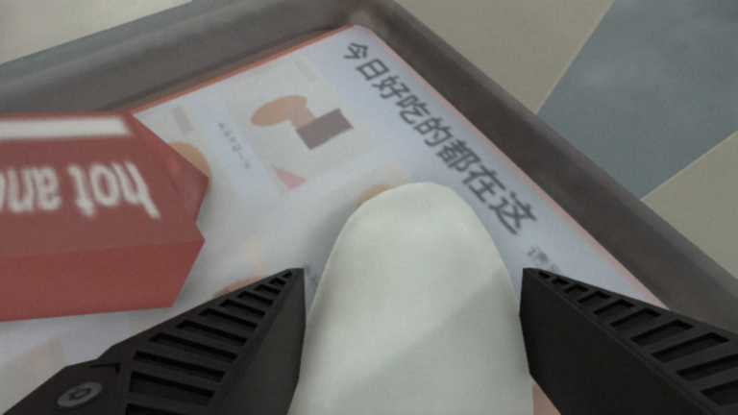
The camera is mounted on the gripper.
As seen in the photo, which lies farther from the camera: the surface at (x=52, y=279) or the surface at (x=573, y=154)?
Between the surface at (x=573, y=154) and the surface at (x=52, y=279), the one that lies farther from the camera is the surface at (x=573, y=154).
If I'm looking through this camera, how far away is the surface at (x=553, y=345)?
The estimated depth of the surface at (x=553, y=345) from the camera is 0.078 metres.
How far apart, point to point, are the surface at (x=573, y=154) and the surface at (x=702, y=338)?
The vector from the surface at (x=573, y=154) to the surface at (x=702, y=338) has a length of 0.087 metres.
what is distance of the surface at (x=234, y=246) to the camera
In this image, the depth of the surface at (x=234, y=246) is roughly 0.130 metres.
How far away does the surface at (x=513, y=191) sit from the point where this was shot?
The scene depth at the surface at (x=513, y=191) is 0.142 metres.
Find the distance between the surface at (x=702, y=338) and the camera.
From the viewpoint of this photo, the surface at (x=702, y=338) is 0.060 metres away.
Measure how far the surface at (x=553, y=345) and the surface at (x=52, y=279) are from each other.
The distance separating the surface at (x=553, y=345) and the surface at (x=52, y=279) is roughly 0.141 metres.
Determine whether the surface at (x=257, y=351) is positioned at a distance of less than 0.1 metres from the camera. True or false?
True.
